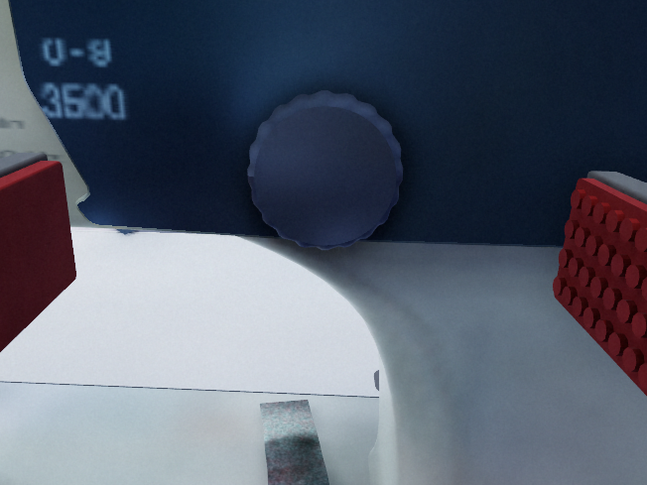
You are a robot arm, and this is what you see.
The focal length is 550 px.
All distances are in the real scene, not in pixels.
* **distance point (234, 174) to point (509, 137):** 60 mm.
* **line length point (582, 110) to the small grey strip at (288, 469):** 196 mm.
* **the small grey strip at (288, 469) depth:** 246 mm.
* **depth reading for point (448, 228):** 127 mm.
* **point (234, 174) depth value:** 123 mm.
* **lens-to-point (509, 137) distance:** 120 mm.
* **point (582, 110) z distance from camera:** 118 mm.
